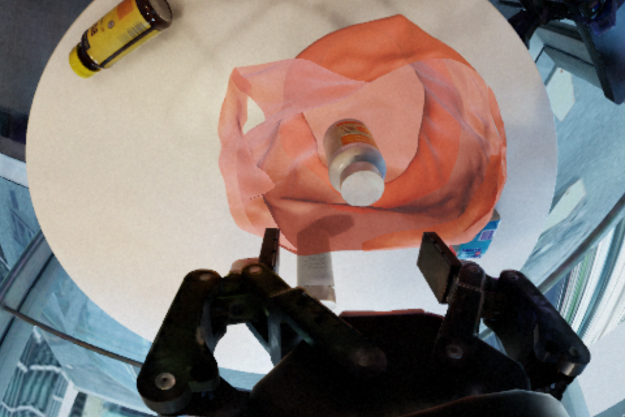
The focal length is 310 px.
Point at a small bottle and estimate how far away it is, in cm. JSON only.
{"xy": [349, 137], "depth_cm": 28.5}
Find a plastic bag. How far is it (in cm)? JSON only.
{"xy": [379, 63], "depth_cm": 18.7}
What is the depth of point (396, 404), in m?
0.064
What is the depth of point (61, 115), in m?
0.311
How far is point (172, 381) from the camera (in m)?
0.067
